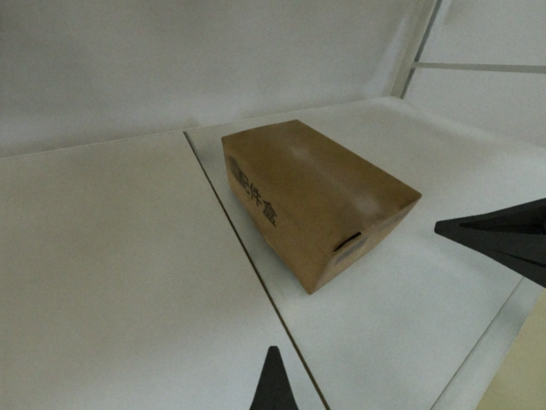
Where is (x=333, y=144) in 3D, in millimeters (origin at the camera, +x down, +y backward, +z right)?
(-66, -199, 66)

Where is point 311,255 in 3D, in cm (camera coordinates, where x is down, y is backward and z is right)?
(3.5, -12.8, 2.7)

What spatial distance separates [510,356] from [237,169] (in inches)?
56.68

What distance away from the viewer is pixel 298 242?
135 mm

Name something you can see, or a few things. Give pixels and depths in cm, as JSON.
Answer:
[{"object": "small sealed brown carton", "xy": [324, 207], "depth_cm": 13.7}]

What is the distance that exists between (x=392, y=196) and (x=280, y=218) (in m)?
0.10

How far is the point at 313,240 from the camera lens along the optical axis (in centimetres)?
11.8

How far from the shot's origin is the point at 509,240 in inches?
4.90

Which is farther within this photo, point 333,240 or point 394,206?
point 394,206

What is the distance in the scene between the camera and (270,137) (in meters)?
0.20

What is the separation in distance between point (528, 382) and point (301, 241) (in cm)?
138.2

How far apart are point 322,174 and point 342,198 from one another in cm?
3.1

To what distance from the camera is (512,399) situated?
704 mm

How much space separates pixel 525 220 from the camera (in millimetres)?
141

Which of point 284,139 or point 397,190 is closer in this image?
point 397,190

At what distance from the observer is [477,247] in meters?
0.14

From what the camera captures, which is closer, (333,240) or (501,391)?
(333,240)

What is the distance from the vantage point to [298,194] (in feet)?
0.47
